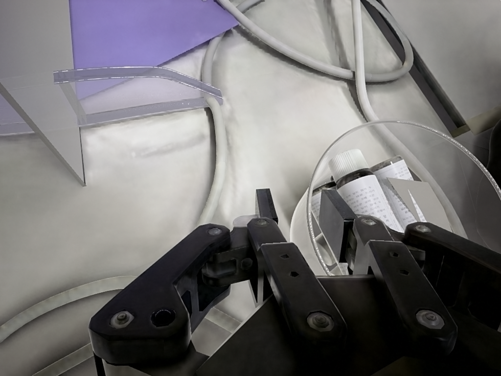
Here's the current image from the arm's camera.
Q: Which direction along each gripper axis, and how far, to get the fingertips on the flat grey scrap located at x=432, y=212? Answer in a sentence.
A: Head 4 inches right, 1 inch down and 1 inch forward.
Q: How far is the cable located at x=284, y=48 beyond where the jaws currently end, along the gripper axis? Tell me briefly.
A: 5 inches ahead.
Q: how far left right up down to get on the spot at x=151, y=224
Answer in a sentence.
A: Slide 4 inches left and 1 inch down.
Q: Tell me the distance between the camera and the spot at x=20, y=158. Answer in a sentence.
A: I'd estimate 9 inches.
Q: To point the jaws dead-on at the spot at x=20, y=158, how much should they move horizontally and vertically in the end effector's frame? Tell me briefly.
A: Just 7 inches left and 0 inches up.
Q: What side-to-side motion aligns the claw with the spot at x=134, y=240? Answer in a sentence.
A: I'd say 4 inches left.
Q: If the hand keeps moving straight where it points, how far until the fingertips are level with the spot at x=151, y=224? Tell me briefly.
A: Around 2 inches to go.
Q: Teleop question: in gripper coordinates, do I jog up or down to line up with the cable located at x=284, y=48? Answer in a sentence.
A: In gripper coordinates, pointing straight at the cable located at x=284, y=48 requires the gripper to move up.
